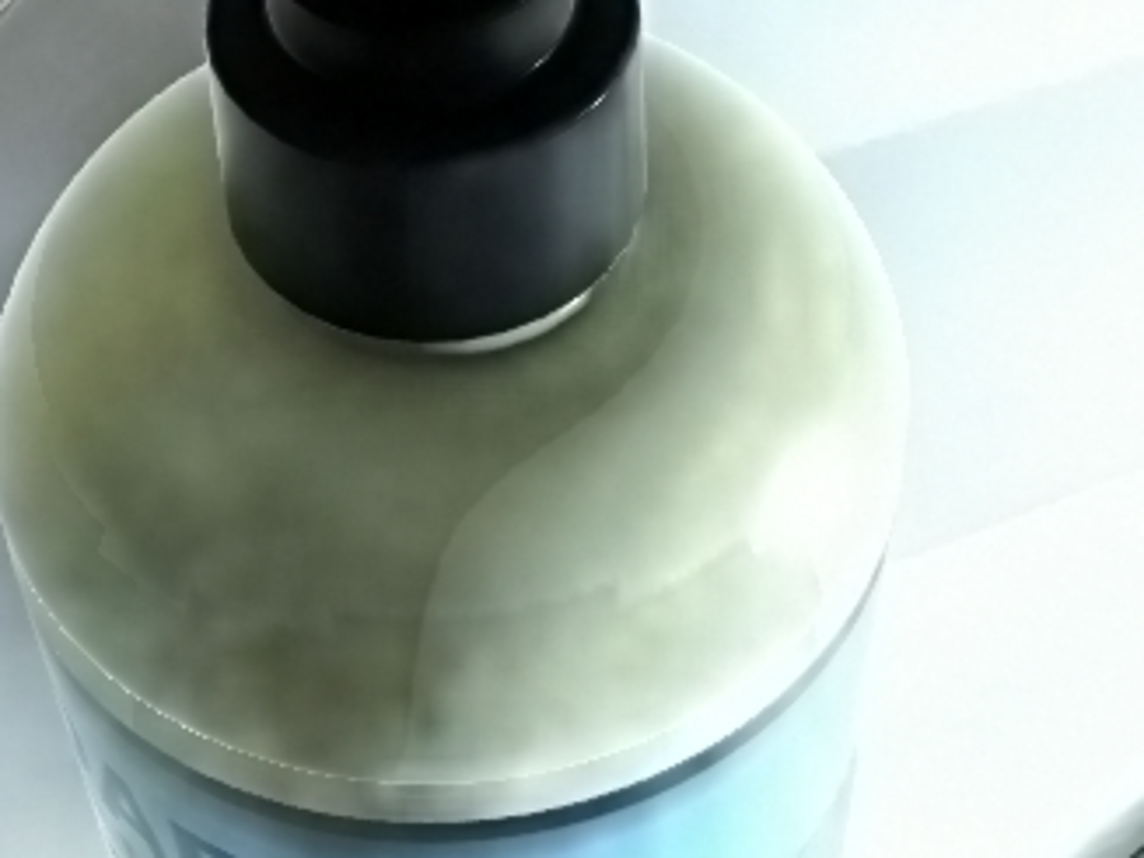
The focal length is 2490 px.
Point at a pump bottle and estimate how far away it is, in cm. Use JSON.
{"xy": [523, 719], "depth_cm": 16.0}
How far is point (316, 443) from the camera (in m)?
0.16
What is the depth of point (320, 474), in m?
0.16
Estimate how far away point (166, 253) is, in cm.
16.9
